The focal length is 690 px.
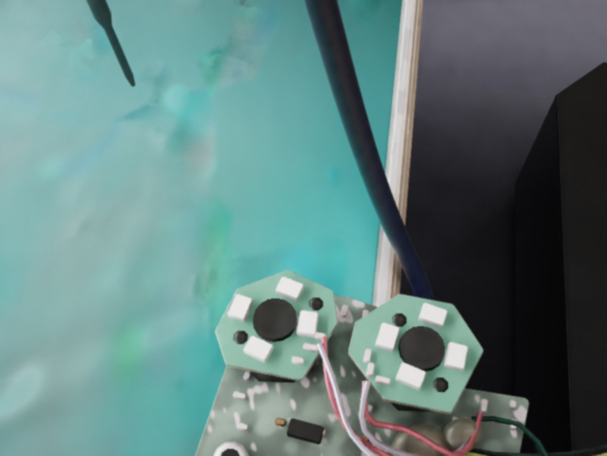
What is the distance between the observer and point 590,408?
676 mm

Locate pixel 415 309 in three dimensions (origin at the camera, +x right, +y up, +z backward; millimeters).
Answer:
(19, -14, -117)

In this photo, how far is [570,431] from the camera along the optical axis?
667 millimetres

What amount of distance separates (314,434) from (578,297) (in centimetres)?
68.2

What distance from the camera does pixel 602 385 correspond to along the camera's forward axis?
68.7 cm

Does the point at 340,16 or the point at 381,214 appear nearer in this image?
the point at 340,16

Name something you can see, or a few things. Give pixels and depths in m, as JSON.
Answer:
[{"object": "screwdriver cable", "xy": [375, 178], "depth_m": 0.166}]

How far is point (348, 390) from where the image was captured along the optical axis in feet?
0.398

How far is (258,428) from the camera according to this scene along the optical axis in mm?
118

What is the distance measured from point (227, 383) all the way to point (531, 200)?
0.870 meters

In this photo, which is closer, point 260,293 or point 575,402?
point 260,293

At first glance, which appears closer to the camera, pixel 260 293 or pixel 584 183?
pixel 260 293

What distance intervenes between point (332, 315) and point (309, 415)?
18 mm

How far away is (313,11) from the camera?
12.2 centimetres

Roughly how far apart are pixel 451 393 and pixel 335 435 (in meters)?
0.022

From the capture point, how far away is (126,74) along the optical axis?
0.195 metres

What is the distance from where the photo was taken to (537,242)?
87.0 centimetres

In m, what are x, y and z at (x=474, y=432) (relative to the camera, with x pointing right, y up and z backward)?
(0.028, -0.034, -0.115)
